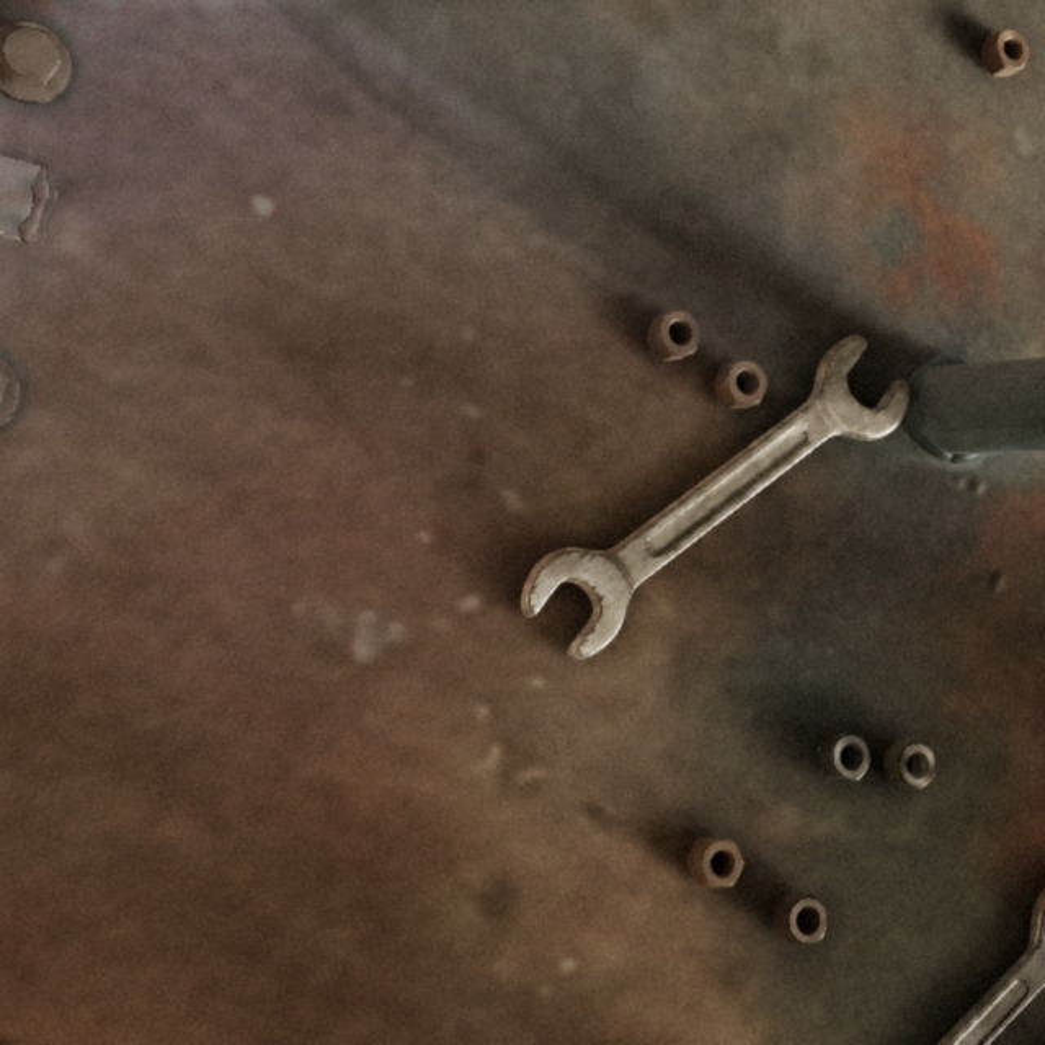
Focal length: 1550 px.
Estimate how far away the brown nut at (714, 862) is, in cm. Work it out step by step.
True size: about 1.8 cm
Opposite edges: (687, 862), (744, 862)
Size in pixels = 744 - 687 = 57 px
Distance from the camera = focal length * true size / size in pixels = 1550 * 1.8 / 57 = 48.9 cm
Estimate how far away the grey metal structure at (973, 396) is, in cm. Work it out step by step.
True size: about 3.5 cm
Opposite edges: (973, 362), (973, 458)
Size in pixels = 458 - 362 = 96 px
Distance from the camera = focal length * true size / size in pixels = 1550 * 3.5 / 96 = 56.5 cm
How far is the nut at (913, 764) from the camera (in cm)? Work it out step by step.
True size: about 1.7 cm
Opposite edges: (883, 764), (935, 764)
Size in pixels = 935 - 883 = 52 px
Distance from the camera = focal length * true size / size in pixels = 1550 * 1.7 / 52 = 50.7 cm
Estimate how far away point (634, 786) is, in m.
0.480
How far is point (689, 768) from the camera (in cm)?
48.8
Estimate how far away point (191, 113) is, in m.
0.450
